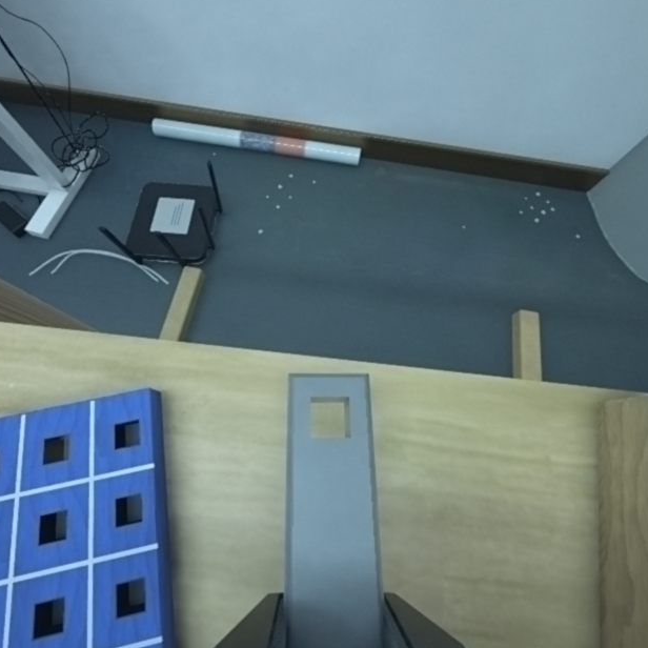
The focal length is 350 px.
- the board at <13, 595> left-right relation to gripper: left
- camera depth of the board at <13, 595> (centimeters): 9.7
